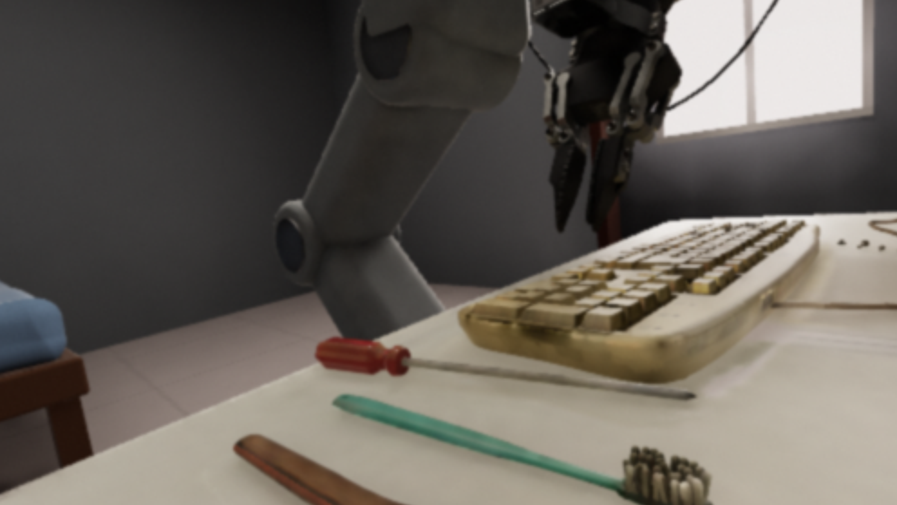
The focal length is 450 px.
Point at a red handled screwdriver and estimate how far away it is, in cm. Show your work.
Position in the image: (349, 355)
Edges: (316, 351), (692, 393)
Size in the image = √((692 − 316)² + (393 − 351)²) = 378 px
True size ≈ 19.6 cm
Depth = focal length × true size / size in the image = 450 × 19.6 / 378 = 23.3 cm
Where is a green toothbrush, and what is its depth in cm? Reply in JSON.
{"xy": [680, 487], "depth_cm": 12.3}
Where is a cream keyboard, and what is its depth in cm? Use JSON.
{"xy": [635, 319], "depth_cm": 23.1}
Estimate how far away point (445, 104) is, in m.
0.622
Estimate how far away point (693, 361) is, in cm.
20.5
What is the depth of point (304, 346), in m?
2.024
